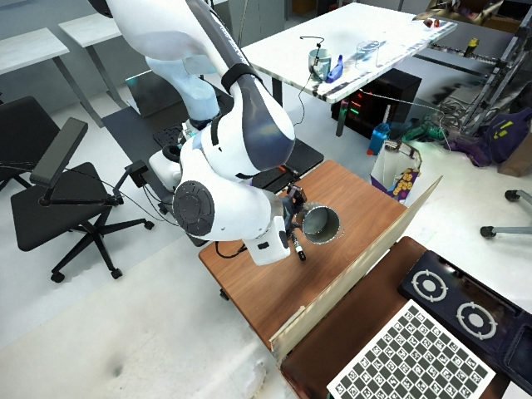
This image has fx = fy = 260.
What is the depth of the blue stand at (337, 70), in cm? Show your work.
Actual span: about 11.4 cm
Opposite edges: (330, 82), (342, 62)
Span in the image = sqrt((342 - 330)^2 + (82 - 62)^2) = 23 px
Depth = focal length * actual span / span in the image = 260 * 11.4 / 23 = 128.9 cm
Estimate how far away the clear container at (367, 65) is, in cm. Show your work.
Actual span: about 16.3 cm
Opposite edges: (365, 72), (368, 40)
Span in the image = sqrt((368 - 365)^2 + (72 - 40)^2) = 32 px
Depth = focal length * actual span / span in the image = 260 * 16.3 / 32 = 132.4 cm
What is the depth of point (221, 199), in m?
0.320
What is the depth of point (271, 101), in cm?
34.4
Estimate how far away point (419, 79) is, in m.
1.859
